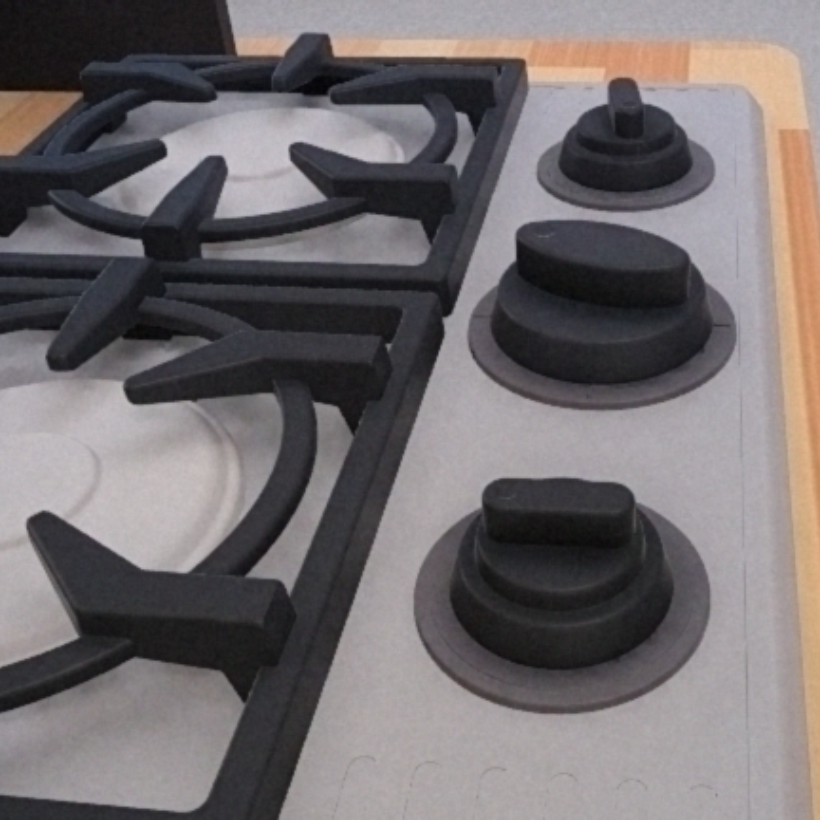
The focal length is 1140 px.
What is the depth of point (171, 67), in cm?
33.3
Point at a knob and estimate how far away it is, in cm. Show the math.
Pixel: (551, 545)
Opposite edges: (450, 573), (673, 573)
Size in the image = 673 - 450 = 223 px
Actual size ~ 3.5 cm
Depth = focal length * actual size / size in the image = 1140 * 3.5 / 223 = 17.9 cm
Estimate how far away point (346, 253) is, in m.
0.280
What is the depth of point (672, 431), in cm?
21.9
